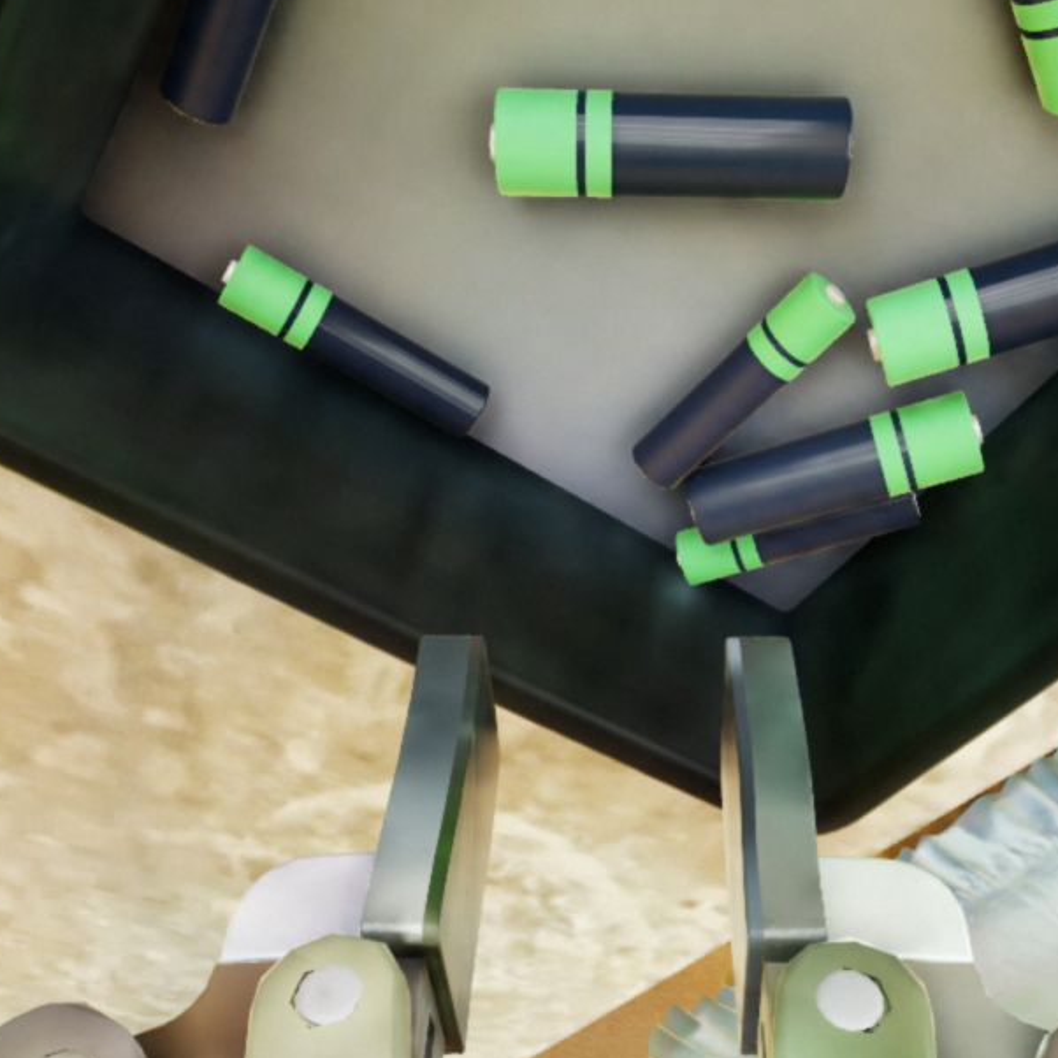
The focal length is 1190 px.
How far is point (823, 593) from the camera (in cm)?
23.2
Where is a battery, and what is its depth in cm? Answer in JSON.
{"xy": [714, 134], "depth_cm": 16.2}
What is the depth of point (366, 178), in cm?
17.9
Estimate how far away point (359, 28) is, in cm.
16.5
